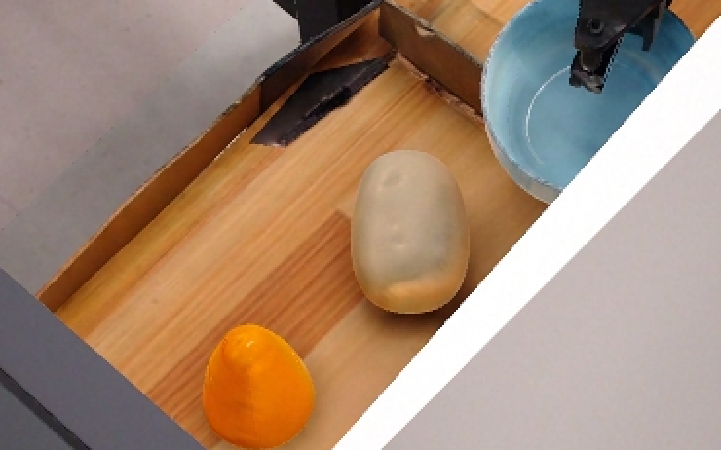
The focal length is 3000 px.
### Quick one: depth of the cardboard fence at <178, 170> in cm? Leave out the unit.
102.4

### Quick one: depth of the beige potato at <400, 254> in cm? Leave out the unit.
98.3

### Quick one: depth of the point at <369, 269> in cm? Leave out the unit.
98.8

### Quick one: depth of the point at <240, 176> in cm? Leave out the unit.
104.0

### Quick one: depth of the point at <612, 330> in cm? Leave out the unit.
63.0

